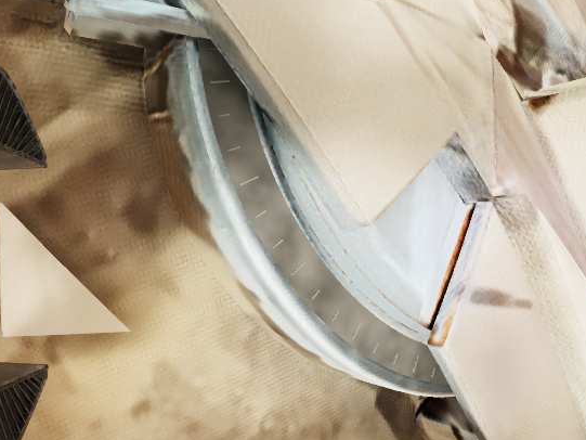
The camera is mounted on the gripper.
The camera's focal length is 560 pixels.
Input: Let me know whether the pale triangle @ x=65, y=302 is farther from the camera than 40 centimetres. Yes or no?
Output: no
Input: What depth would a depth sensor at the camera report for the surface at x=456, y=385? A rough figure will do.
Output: approx. 23 centimetres
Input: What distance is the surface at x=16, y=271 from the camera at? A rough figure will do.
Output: approx. 19 centimetres
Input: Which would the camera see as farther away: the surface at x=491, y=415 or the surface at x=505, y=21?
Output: the surface at x=505, y=21
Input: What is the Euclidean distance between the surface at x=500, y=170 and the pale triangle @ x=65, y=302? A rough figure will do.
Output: approx. 19 centimetres
